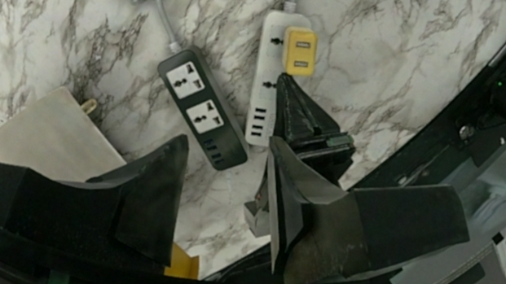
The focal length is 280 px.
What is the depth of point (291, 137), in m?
0.217
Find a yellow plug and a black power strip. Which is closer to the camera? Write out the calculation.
Yellow plug: at (301, 62), depth ≈ 25.0 cm
Black power strip: at (222, 151), depth ≈ 34.4 cm
Depths: 25.0 < 34.4
Closer: yellow plug
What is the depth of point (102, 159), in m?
0.273
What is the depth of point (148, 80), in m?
0.339
